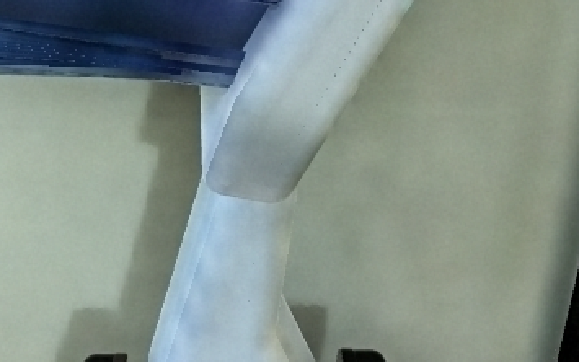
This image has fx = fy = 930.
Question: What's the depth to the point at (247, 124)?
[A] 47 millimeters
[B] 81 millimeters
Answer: B

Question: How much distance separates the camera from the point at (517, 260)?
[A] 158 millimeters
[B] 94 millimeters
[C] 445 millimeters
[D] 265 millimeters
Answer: A

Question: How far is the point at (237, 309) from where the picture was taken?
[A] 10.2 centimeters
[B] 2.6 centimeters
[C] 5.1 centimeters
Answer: A

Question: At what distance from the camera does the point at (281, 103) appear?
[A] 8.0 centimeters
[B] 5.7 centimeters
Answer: A

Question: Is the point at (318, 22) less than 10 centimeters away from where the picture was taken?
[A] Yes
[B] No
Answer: A

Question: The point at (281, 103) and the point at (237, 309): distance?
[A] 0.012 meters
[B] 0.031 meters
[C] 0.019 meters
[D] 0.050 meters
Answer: B

